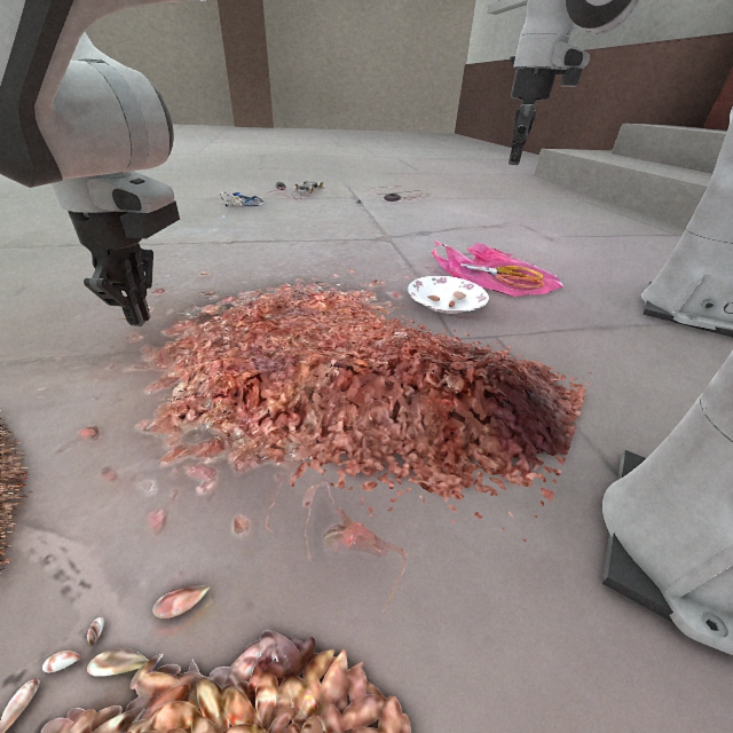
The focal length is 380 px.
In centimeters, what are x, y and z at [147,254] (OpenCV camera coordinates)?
(-33.8, -17.2, 58.5)

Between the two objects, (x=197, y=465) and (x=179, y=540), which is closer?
(x=179, y=540)

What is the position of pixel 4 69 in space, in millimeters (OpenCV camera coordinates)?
(-262, -215, 275)

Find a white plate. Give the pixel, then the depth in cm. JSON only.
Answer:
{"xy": [443, 288], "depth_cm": 78.7}

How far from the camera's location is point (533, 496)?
39.2cm

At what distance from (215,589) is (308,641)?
89 millimetres

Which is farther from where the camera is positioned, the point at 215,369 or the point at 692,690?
the point at 215,369

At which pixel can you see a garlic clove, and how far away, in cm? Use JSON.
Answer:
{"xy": [186, 594], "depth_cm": 29.2}

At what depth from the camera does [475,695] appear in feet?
0.850

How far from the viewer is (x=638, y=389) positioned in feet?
1.791

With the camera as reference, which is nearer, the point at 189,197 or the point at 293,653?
the point at 293,653

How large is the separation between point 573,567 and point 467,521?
0.308 feet

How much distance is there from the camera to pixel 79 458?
407mm

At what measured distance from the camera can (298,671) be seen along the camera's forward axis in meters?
0.259

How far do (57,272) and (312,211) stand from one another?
73.9 cm

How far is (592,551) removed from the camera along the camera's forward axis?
34.6cm

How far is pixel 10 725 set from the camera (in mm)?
238

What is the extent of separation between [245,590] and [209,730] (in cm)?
8.9

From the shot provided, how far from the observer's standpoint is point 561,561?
337 millimetres
